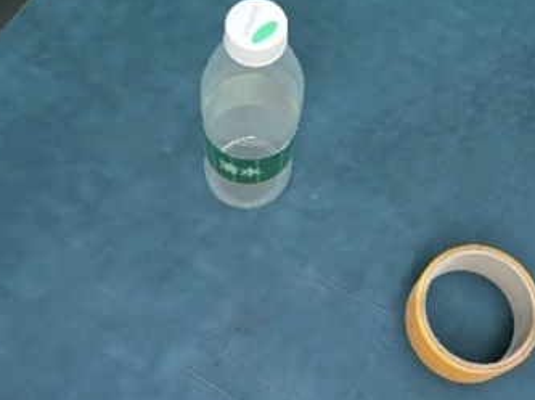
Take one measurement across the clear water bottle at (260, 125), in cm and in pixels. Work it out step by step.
Physical size ≈ 6.0 cm
Edge pixels: (202, 125), (298, 125)
Apparent size = 298 − 202 = 96 px
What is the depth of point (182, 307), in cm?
55.4
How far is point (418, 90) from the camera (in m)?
0.65
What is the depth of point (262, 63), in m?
0.41
